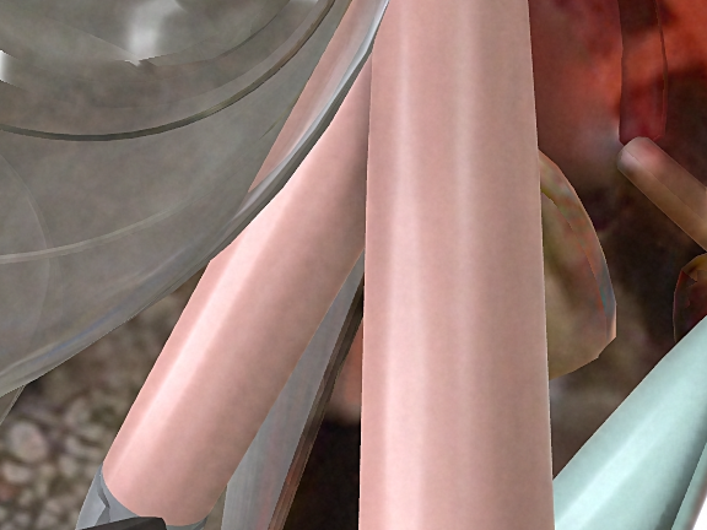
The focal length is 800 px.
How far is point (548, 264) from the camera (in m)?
0.199
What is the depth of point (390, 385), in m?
0.101
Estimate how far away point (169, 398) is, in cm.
15.8
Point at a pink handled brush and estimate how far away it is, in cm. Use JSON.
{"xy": [437, 477], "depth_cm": 9.5}
